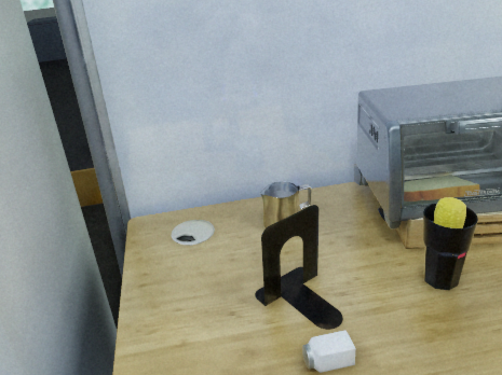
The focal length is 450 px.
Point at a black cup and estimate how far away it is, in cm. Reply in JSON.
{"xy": [438, 246], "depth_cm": 68.9}
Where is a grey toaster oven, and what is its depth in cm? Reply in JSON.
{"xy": [416, 164], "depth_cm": 76.2}
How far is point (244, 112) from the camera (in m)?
1.003
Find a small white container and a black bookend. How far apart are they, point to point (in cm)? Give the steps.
Small white container: at (341, 352), depth ≈ 60.3 cm
Black bookend: at (274, 239), depth ≈ 69.0 cm
Offset in the image plane ≈ 16.2 cm
Depth offset = 69.0 − 60.3 = 8.7 cm
Straight-line distance = √(offset in the image plane² + depth offset²) = √(16.2² + 8.7²) = 18.4 cm
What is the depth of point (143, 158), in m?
1.001
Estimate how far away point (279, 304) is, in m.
0.737
